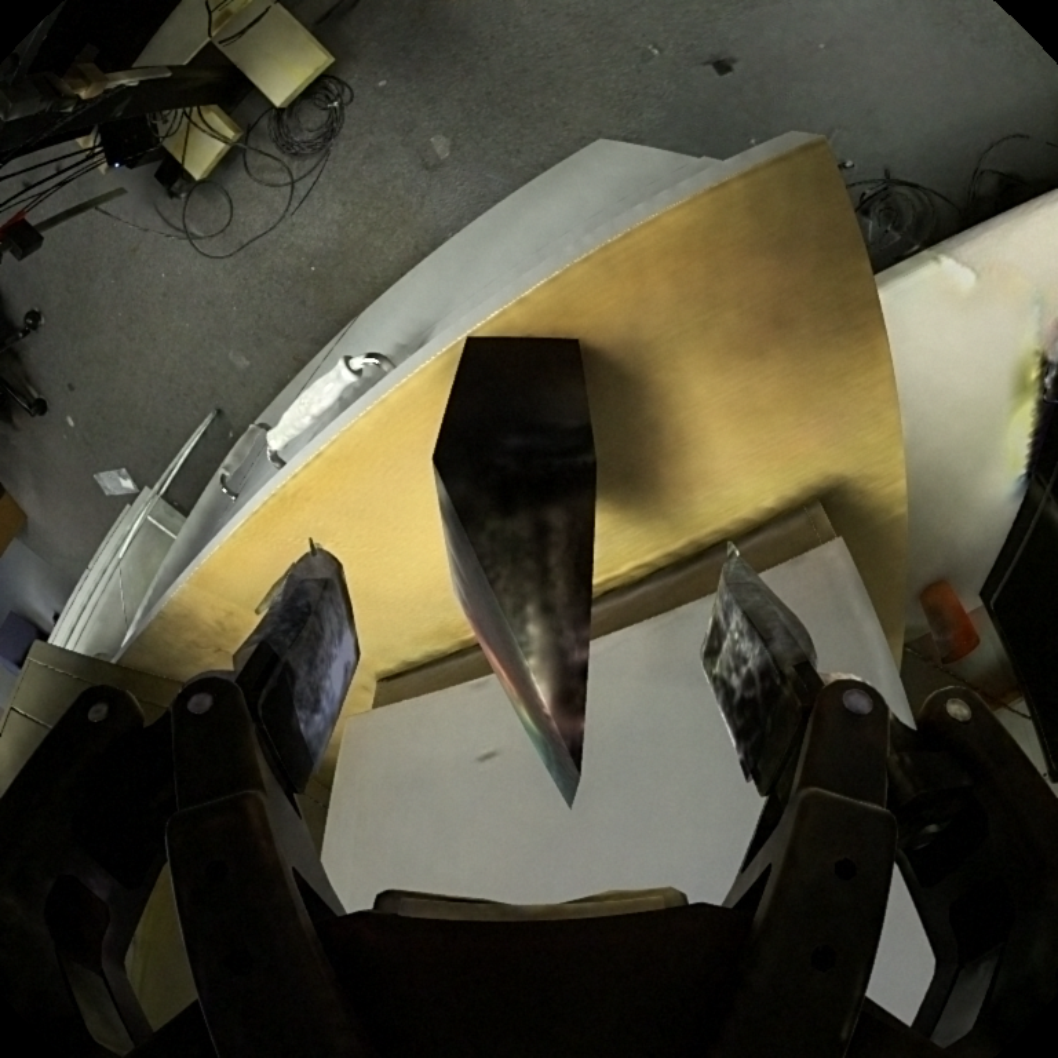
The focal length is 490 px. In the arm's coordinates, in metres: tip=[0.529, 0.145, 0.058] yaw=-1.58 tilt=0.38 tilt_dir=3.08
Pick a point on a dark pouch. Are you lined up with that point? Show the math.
Dark pouch: at (536, 400)
Where the gripper would land: (533, 500)
Gap right in the image ≈ 0.000 m
Gap up in the image ≈ 0.006 m
Image right, in the arm's axes = (cos(yaw), sin(yaw)) = (cos(-1.58), sin(-1.58)) = (-0.009, -1.000)
Image up, in the arm's axes = (-sin(yaw), cos(yaw)) = (1.000, -0.009)
Move = gap right × image right + gap up × image up = 0.000 × (-0.009, -1.000) + 0.006 × (1.000, -0.009) = (0.006, 0.000) m
New position = tip + move = (0.529, 0.145) + (0.006, 0.000) = (0.535, 0.145) m
Distance to move = √(0.006² + 0.000²) = 0.006 m
Lined up (within 0.02 m)? 0.006 < 0.02, so yes
